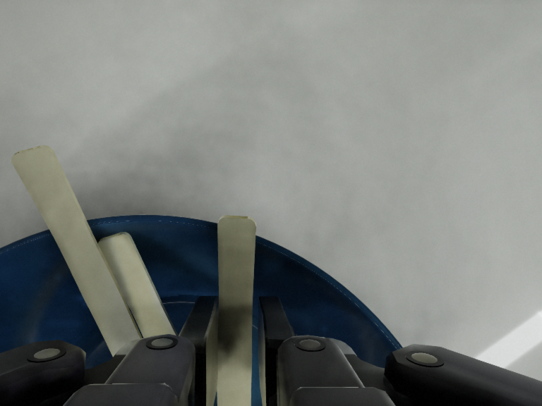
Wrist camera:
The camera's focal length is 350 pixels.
far object the beige cutlery near x=241, y=228 vs the point at x=172, y=305 ... The point at x=172, y=305.
the point at x=319, y=283 observed depth ... 0.099 m.
depth to the point at x=86, y=253 ... 0.092 m.
the point at x=333, y=294 camera range ... 0.099 m.
camera-to-point at x=252, y=291 distance ... 0.098 m.
